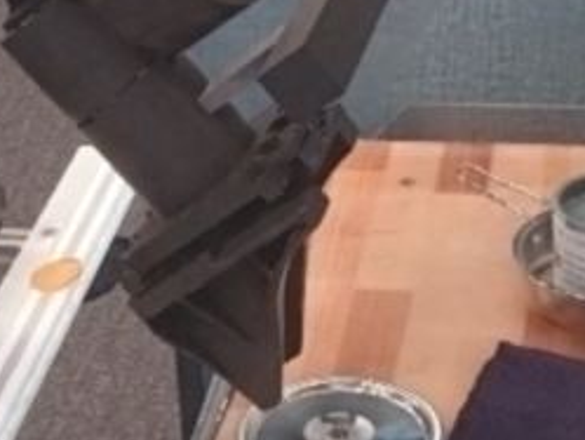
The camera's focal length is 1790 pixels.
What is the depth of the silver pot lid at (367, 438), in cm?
81.8
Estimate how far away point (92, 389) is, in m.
1.817
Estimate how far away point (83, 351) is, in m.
1.878
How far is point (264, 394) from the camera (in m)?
0.805
